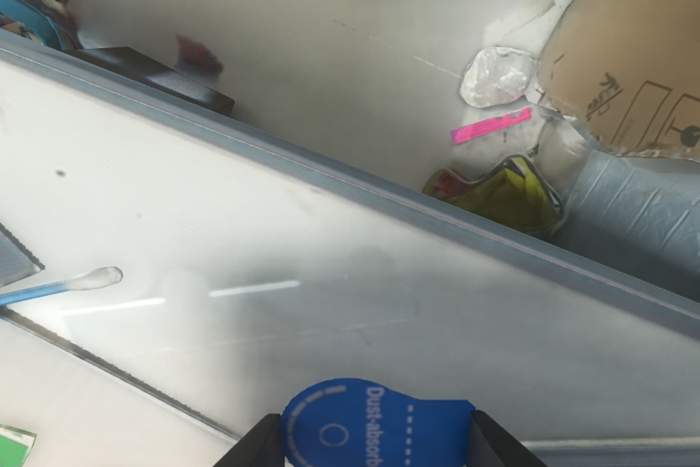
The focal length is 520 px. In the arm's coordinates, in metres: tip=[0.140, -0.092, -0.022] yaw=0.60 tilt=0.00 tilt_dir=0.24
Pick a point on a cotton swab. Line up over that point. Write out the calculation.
Cotton swab: at (82, 280)
Spot straight below the gripper: (372, 339)
Gap right in the image ≈ -0.075 m
Gap up in the image ≈ 0.023 m
Image right, in the arm's axes = (cos(yaw), sin(yaw)) = (cos(0.60), sin(0.60)) = (0.825, 0.565)
Image up, in the arm's axes = (-sin(yaw), cos(yaw)) = (-0.565, 0.825)
Move = gap right × image right + gap up × image up = -0.075 × (0.825, 0.565) + 0.023 × (-0.565, 0.825) = (-0.075, -0.023) m
Target = tip + move = (0.140, -0.092) + (-0.075, -0.023) = (0.065, -0.115) m
Distance to move = √((-0.075)² + (-0.023)²) = 0.078 m
Lined up to begin with (within 0.02 m)? 0.078 ≥ 0.02, so no
